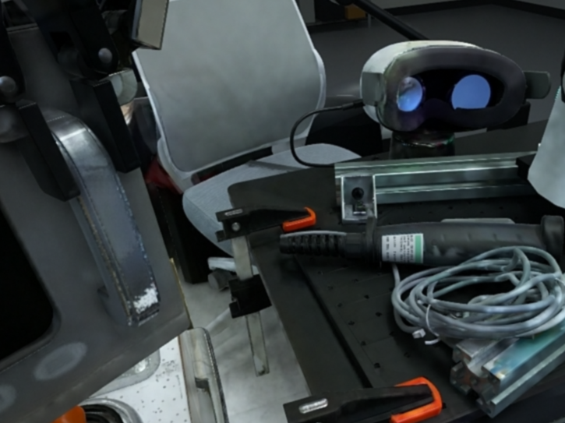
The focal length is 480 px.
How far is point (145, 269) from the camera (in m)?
0.21
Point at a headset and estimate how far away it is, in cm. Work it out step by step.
Position in the image: (396, 73)
Endpoints: (360, 87), (550, 87)
Apparent span = 550 - 360 = 190 px
Real span ~ 20.5 cm
Depth = focal length * real span / apparent span = 480 * 20.5 / 190 = 51.8 cm
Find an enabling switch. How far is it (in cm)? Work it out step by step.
Position in the image: (425, 236)
Endpoints: (279, 241), (563, 242)
Apparent span = sqrt((563 - 279)**2 + (242 - 241)**2) = 284 px
Real span ~ 25.6 cm
Depth = focal length * real span / apparent span = 480 * 25.6 / 284 = 43.3 cm
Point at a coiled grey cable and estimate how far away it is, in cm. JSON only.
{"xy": [435, 322], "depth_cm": 33.1}
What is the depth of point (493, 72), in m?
0.53
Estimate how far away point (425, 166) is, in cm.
54.5
